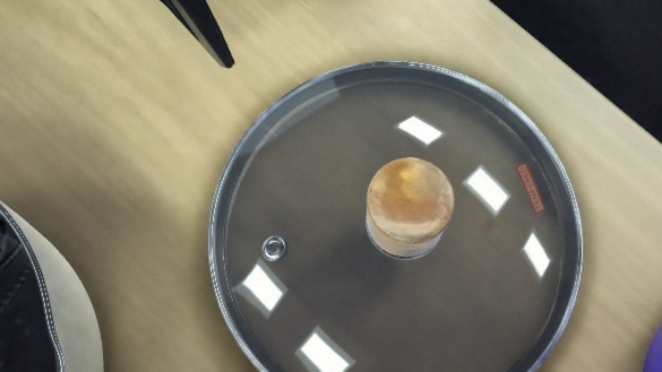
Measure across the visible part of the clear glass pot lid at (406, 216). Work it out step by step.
True size ≈ 17.0 cm
Edge pixels: (209, 216), (580, 216)
Size in the image = 580 - 209 = 371 px
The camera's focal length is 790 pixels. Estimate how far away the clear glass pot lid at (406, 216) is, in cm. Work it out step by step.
Distance from the camera = focal length × true size / size in the image = 790 × 17.0 / 371 = 36.2 cm
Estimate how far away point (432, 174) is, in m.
0.321
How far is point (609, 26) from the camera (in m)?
1.314
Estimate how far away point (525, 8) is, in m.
1.307
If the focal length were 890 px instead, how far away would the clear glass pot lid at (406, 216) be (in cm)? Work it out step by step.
Distance from the camera = focal length × true size / size in the image = 890 × 17.0 / 371 = 40.8 cm
